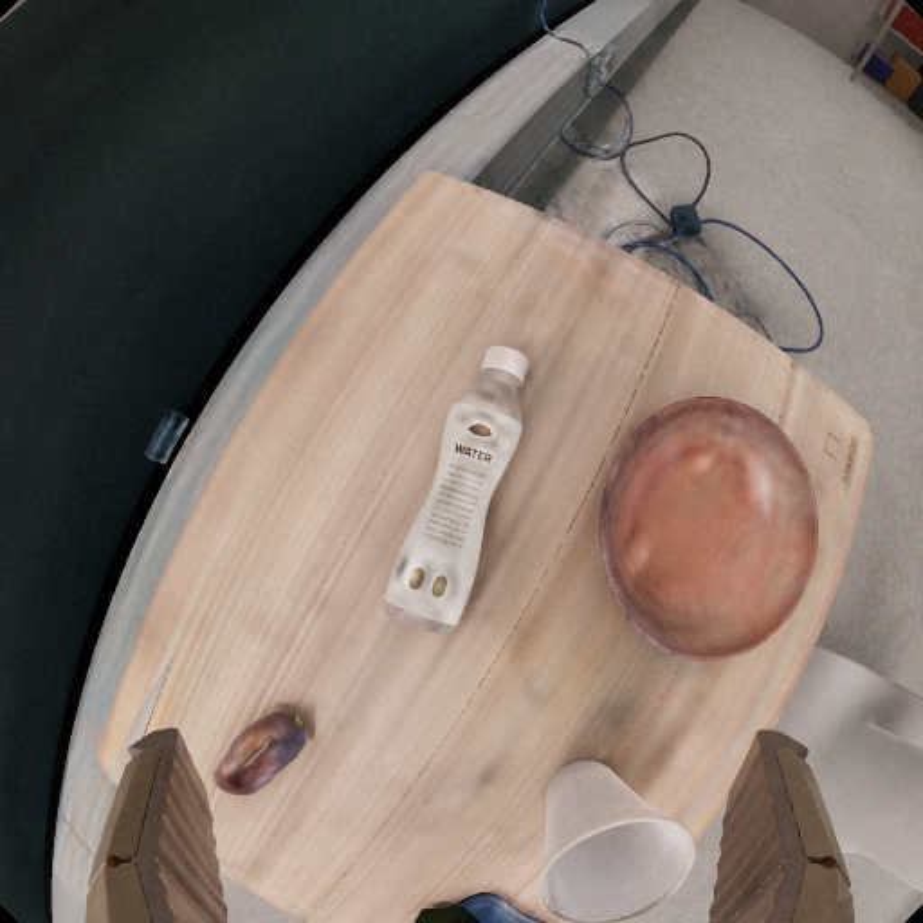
Q: To center the gripper on the whitish cup seen at (604, 860), go left or right?
A: right
Q: Approach-axis distance from fingertips to the white printed water bottle seen at (453, 498), please. [inches] Number only.
A: 8.2
Q: Sideways distance, fingertips to the surface at (676, 603) (inches)? Number only. Count right as positive.
A: 6.8
Q: How much more forward travel do the fingers need to be level with the whitish cup seen at (604, 860) (inches)? Number only.
A: 3.9
